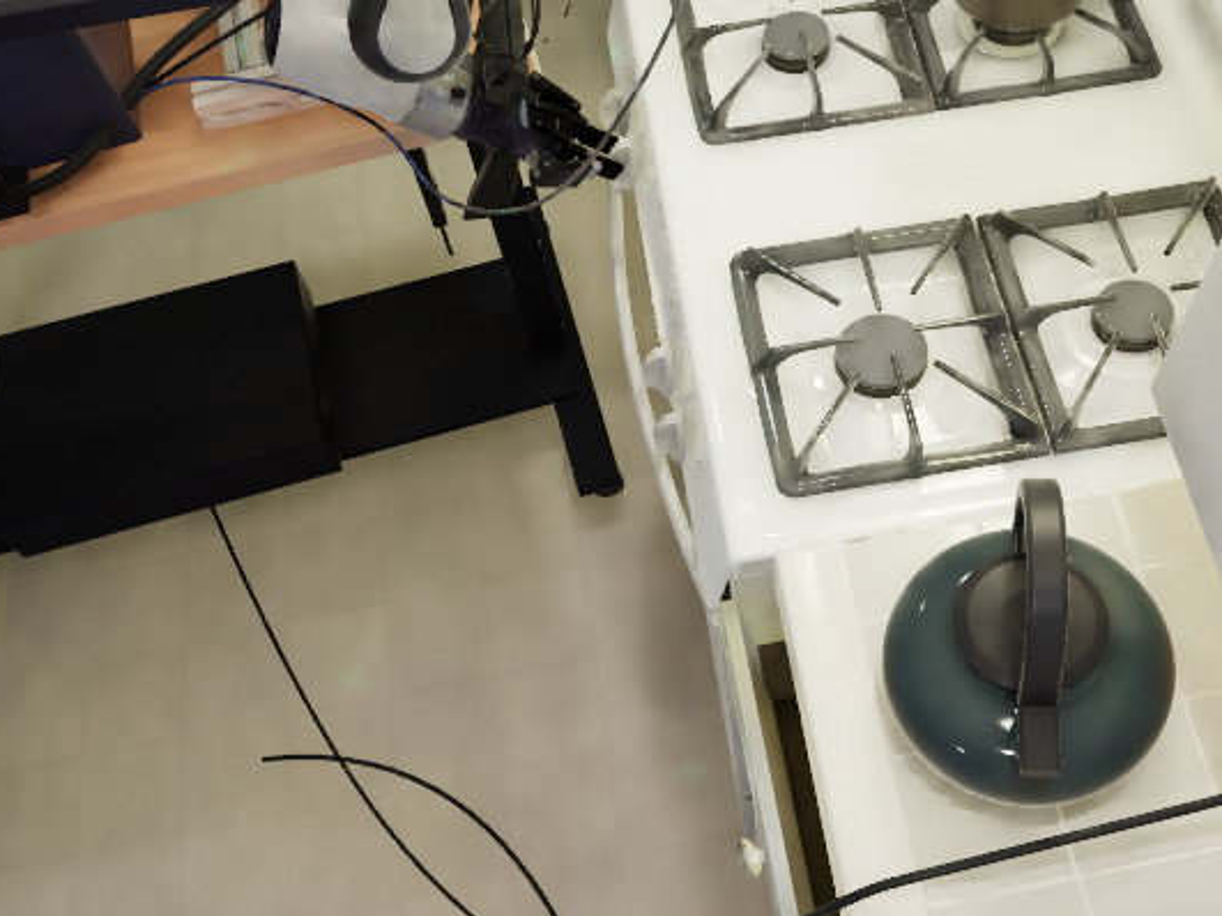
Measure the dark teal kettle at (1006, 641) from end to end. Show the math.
True size ≈ 20.2 cm
Edge pixels: (935, 555), (1121, 779)
Size in pixels = √((1121 - 935)² + (779 - 555)²) = 291 px
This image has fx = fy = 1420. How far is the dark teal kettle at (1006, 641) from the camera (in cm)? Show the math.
Distance = focal length · true size / size in pixels = 1420 · 20.2 / 291 = 98.6 cm
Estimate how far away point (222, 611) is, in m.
2.180
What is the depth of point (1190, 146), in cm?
134.4
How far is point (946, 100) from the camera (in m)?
1.372
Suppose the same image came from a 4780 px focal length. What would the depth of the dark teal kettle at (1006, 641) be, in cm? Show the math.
Distance = focal length · true size / size in pixels = 4780 · 20.2 / 291 = 331.8 cm
